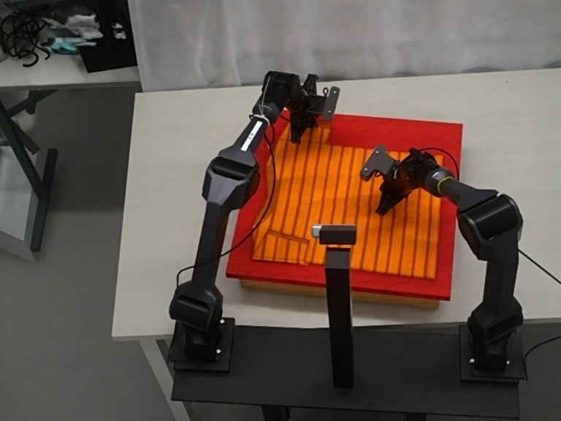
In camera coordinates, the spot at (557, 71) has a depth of 238 cm.
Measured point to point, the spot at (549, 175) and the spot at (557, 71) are 33 cm apart.
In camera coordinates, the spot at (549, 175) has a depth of 221 cm.
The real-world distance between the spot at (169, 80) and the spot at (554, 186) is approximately 100 cm.
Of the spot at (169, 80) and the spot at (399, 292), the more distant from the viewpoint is the spot at (169, 80).
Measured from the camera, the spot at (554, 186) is 219 cm away.
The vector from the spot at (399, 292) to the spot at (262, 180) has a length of 42 cm.
